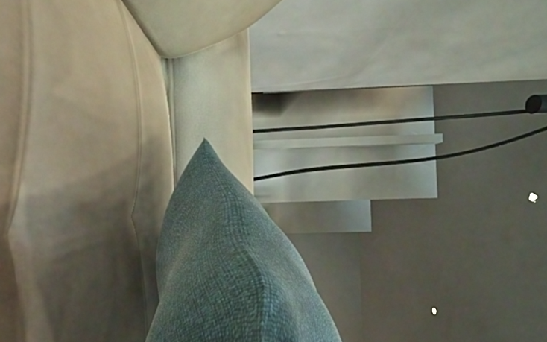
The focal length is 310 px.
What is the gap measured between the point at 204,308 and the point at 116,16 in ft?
1.22

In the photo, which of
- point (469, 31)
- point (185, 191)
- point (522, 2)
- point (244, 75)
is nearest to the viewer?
point (185, 191)

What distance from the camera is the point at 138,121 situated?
36.8 centimetres

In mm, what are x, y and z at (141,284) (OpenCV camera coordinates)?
(-159, 135, 351)

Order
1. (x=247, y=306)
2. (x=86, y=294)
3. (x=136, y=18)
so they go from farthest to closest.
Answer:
(x=136, y=18), (x=86, y=294), (x=247, y=306)

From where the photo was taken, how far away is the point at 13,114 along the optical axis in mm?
160

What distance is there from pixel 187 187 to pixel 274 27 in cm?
113.4

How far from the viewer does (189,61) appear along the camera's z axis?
0.58 m

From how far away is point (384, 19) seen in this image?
1.32 metres

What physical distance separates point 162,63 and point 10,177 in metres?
0.47

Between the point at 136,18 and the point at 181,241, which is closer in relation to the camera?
the point at 181,241

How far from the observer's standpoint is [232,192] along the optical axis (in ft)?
0.84

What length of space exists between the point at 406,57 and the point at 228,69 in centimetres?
138.5

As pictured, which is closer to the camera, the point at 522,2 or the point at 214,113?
the point at 214,113

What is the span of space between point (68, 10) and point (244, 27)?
1.261ft

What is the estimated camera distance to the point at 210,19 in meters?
0.50

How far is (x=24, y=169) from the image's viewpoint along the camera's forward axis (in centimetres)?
17.2

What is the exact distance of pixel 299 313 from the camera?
10.6 cm

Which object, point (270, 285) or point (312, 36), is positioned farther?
point (312, 36)

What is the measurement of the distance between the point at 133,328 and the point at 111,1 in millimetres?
367

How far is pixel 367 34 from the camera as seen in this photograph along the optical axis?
1434 millimetres

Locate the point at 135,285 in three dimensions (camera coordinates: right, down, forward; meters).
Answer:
(-0.157, 0.128, 0.329)

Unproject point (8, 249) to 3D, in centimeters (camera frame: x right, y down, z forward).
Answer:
(-15.6, 4.6, 16.4)
